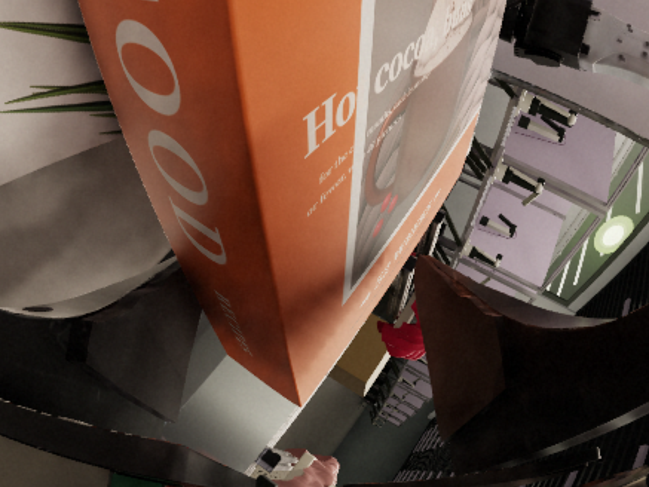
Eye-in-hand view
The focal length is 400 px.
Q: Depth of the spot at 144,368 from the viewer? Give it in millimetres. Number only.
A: 93
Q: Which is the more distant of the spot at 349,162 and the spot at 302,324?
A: spot at 302,324
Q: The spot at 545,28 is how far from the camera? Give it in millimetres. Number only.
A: 326
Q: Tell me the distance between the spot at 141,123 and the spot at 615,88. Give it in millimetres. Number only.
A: 850
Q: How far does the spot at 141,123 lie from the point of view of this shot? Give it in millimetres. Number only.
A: 66
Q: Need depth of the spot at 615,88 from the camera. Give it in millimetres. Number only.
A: 602
